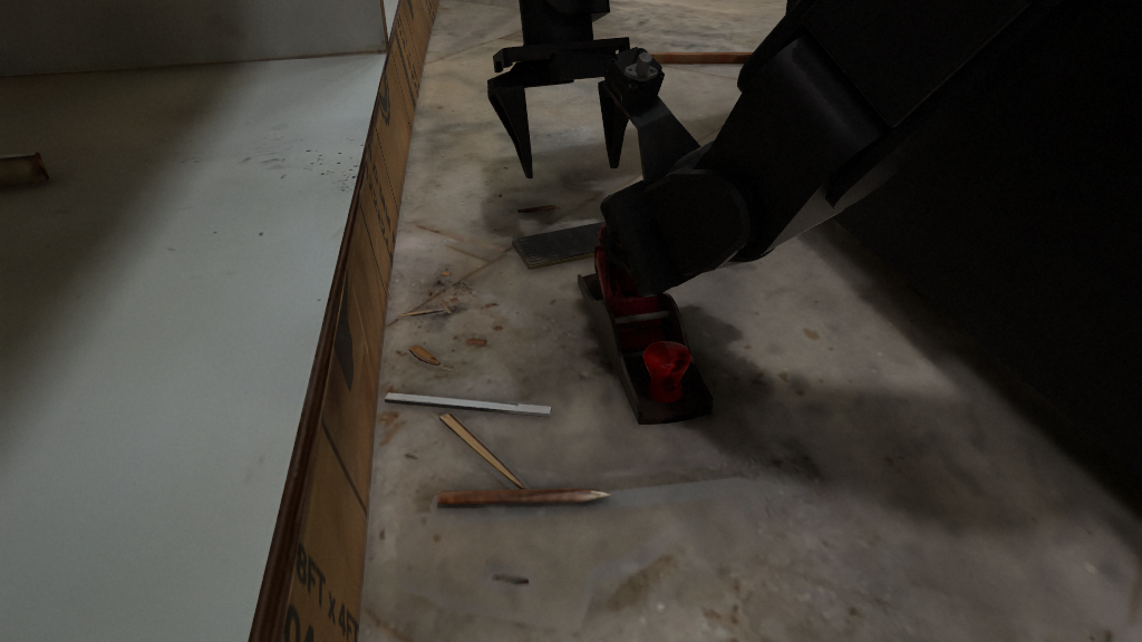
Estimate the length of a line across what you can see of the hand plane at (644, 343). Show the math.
Physical size ≈ 5.5 cm
Edge pixels: (610, 358), (684, 326)
Size in the image = √((684 − 610)² + (358 − 326)²) = 81 px
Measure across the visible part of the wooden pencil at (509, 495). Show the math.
Physical size ≈ 9.6 cm
Edge pixels: (437, 497), (612, 494)
Size in the image = √((612 − 437)² + (497 − 494)²) = 175 px
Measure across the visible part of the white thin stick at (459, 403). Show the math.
Physical size ≈ 10.9 cm
Edge pixels: (385, 397), (550, 411)
Size in the image = √((550 − 385)² + (411 − 397)²) = 166 px
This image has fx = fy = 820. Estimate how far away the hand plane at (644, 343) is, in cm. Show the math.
Depth = focal length × physical size / size in the image = 820 × 5.5 / 81 = 55.7 cm
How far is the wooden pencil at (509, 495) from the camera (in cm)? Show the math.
Depth = focal length × physical size / size in the image = 820 × 9.6 / 175 = 45.0 cm
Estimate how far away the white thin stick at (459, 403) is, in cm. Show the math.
Depth = focal length × physical size / size in the image = 820 × 10.9 / 166 = 53.8 cm
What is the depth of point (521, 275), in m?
0.669
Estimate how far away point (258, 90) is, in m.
0.752
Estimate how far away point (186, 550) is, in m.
0.295
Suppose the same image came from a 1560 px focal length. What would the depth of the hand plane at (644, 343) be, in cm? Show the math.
Depth = focal length × physical size / size in the image = 1560 × 5.5 / 81 = 105.9 cm
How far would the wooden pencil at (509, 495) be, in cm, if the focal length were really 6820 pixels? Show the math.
Depth = focal length × physical size / size in the image = 6820 × 9.6 / 175 = 374.1 cm
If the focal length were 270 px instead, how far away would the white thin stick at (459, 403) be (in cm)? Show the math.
Depth = focal length × physical size / size in the image = 270 × 10.9 / 166 = 17.7 cm
